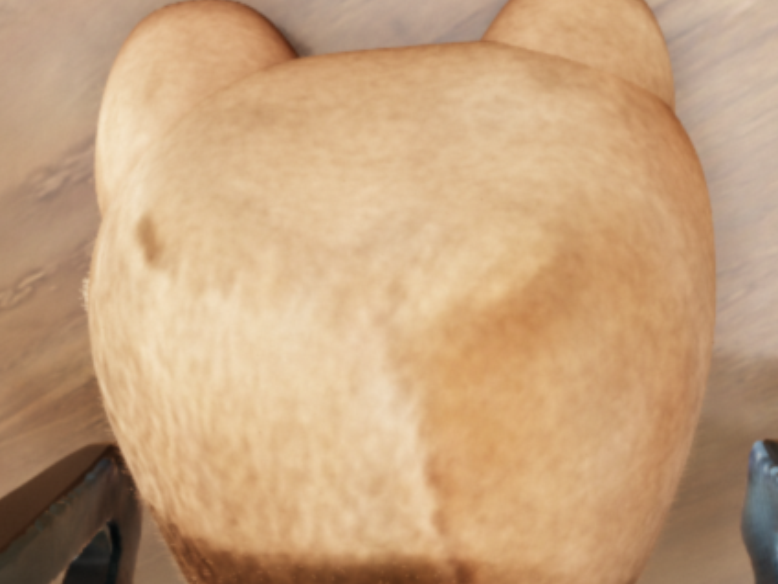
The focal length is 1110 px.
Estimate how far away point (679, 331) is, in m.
0.127
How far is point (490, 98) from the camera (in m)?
0.134
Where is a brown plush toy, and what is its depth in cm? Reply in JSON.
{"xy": [408, 329], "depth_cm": 11.4}
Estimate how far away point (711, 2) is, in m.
0.164
